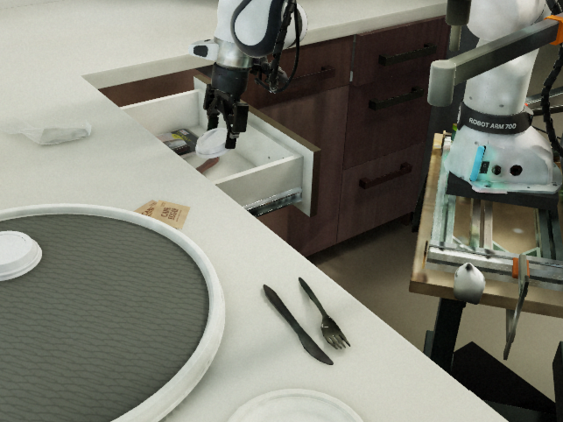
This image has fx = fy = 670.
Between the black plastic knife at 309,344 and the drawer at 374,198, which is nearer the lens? The black plastic knife.
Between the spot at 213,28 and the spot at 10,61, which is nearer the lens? The spot at 10,61.
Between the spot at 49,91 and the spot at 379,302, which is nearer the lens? The spot at 49,91.
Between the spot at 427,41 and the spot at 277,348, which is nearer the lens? The spot at 277,348.
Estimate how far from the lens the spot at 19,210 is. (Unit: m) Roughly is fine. 1.0 metres.
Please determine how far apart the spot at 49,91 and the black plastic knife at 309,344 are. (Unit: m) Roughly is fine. 0.9 metres.
